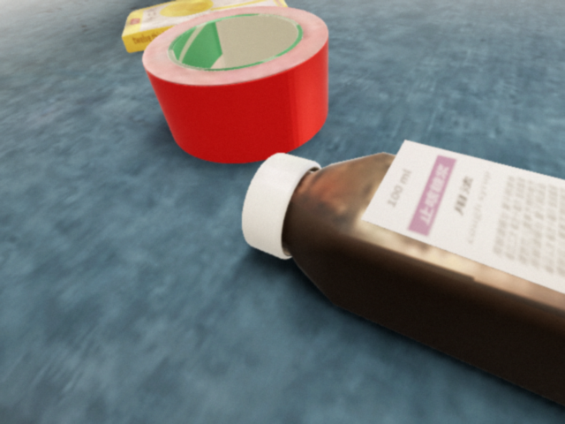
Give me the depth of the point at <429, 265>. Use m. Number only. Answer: 0.082
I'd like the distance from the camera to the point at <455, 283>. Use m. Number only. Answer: 0.079
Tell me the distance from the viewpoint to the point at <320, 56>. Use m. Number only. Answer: 0.164
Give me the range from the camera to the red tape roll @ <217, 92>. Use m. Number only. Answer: 0.150
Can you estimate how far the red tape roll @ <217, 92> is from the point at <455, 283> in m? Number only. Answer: 0.124
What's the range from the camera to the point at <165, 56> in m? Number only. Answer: 0.174
